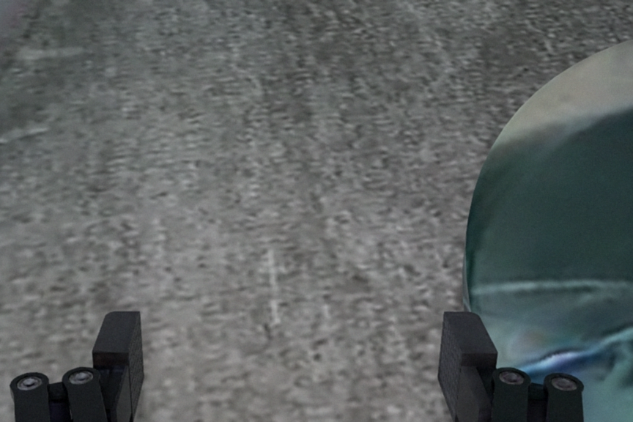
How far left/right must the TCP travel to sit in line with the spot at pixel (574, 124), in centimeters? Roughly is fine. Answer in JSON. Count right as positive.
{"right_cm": 8}
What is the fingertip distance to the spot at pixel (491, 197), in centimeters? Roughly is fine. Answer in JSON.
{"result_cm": 7}
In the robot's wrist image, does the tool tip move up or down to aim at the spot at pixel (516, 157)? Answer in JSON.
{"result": "up"}
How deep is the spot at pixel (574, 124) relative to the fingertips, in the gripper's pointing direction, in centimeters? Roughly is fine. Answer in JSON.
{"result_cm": 6}
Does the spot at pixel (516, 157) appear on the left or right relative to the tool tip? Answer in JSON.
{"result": "right"}
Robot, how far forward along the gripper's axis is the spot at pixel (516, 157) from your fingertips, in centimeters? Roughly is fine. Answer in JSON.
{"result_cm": 5}
